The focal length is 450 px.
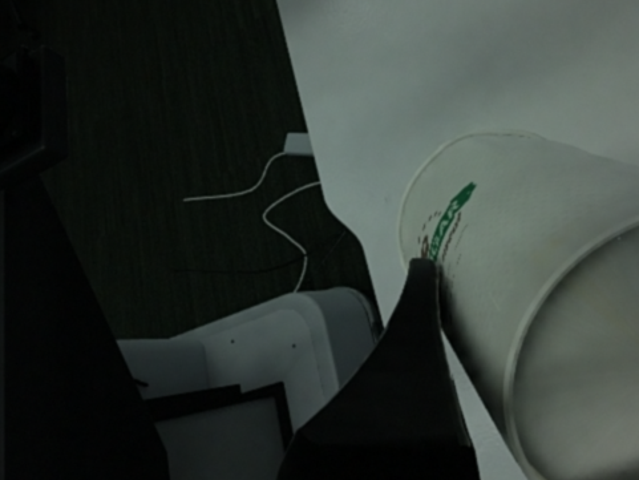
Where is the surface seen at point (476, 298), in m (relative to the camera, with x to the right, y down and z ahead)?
(0.029, 0.011, 0.080)

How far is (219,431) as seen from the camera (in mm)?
678

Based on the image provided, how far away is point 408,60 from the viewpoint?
39.2cm

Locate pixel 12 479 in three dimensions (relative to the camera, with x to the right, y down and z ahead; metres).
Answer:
(-0.191, 0.151, 0.318)

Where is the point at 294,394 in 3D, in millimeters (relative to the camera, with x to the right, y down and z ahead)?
(-38, 262, 792)

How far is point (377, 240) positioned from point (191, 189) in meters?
1.318

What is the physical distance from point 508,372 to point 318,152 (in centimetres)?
37.8

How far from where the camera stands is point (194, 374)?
2.814 ft

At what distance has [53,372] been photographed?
374 mm

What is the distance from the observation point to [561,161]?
0.307ft

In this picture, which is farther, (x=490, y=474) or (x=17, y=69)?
(x=17, y=69)

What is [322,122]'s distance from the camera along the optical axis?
0.430 meters

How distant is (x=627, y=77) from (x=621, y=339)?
31.6 centimetres

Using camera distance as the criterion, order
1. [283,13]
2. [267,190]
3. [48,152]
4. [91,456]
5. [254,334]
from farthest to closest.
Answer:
[267,190] > [254,334] > [283,13] > [91,456] > [48,152]

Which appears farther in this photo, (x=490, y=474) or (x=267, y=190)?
(x=267, y=190)

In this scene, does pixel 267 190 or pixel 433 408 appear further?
pixel 267 190

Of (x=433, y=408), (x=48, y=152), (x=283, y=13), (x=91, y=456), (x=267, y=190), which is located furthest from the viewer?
(x=267, y=190)

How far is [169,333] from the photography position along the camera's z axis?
60.35 inches

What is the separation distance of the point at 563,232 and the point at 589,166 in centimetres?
2.9

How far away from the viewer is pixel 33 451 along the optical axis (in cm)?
33.6

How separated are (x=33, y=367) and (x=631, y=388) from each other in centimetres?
38.7

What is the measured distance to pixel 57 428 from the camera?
363mm

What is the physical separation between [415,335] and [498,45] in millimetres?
350
